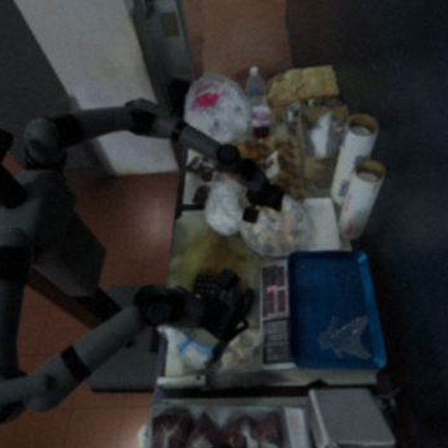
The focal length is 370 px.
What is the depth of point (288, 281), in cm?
104.6
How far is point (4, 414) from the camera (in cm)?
57.6
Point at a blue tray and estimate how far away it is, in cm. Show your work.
Position in the image: (343, 284)
Endpoints: (334, 251), (338, 369)
Apparent size = √((338 - 334)² + (369 - 251)²) = 118 px
Actual size ≈ 32.2 cm
Distance = focal length × actual size / apparent size = 370 × 32.2 / 118 = 101.0 cm
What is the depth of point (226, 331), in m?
0.801
